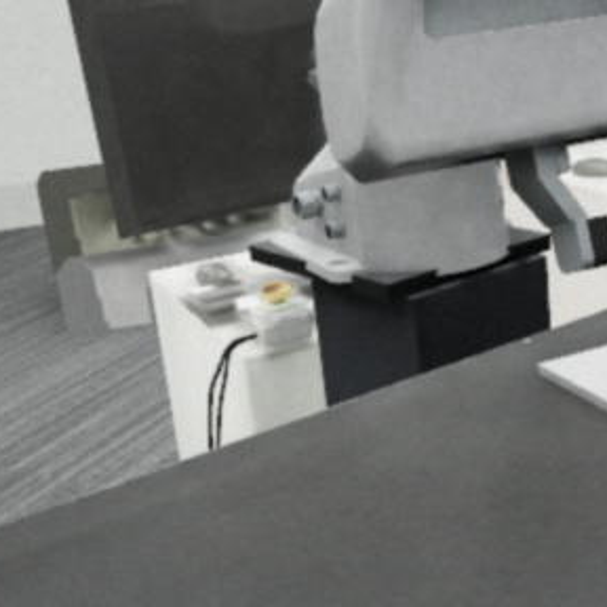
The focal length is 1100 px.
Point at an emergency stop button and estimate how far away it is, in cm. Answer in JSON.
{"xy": [283, 327], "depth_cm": 147.7}
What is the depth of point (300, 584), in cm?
45.8
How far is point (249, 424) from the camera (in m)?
1.492
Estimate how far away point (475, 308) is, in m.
0.863
